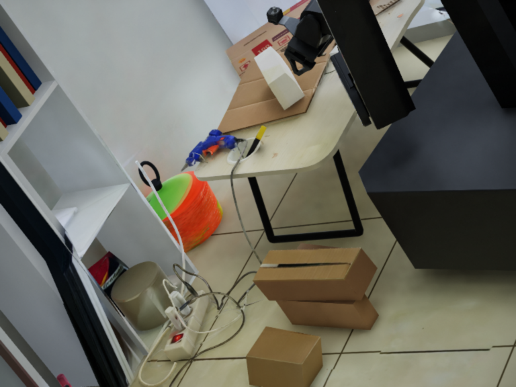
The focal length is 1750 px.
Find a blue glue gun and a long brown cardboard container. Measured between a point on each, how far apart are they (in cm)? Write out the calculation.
Blue glue gun: pixel (216, 141), depth ≈ 383.8 cm
Long brown cardboard container: pixel (357, 270), depth ≈ 343.3 cm
Difference across the image ≈ 39.0 cm
Depth difference = 383.8 − 343.3 = 40.5 cm
Total distance = √(difference across the image² + depth difference²) = √(39.0² + 40.5²) = 56.2 cm
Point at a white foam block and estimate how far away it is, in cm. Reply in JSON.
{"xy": [277, 80], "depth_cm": 378.7}
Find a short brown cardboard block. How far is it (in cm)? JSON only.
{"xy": [273, 368], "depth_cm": 347.9}
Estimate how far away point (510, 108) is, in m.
3.340
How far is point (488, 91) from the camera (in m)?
3.430
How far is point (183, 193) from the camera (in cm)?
403.9
